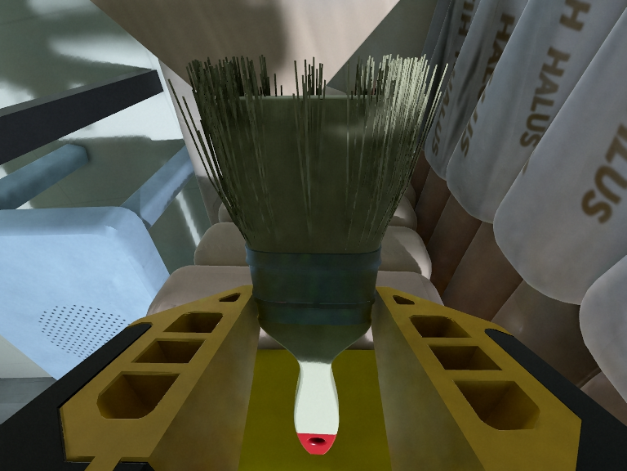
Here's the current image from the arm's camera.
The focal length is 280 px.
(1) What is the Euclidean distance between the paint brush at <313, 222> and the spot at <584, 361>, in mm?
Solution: Roughly 321mm.
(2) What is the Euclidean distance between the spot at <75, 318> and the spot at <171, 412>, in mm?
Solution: Roughly 635mm.
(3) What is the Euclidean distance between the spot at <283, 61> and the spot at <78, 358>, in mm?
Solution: Roughly 708mm.
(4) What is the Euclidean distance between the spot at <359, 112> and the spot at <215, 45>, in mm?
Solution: Roughly 358mm.
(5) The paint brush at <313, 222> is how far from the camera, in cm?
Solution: It's roughly 6.7cm from the lens.
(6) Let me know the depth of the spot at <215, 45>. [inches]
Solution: Roughly 12.9in from the viewpoint.
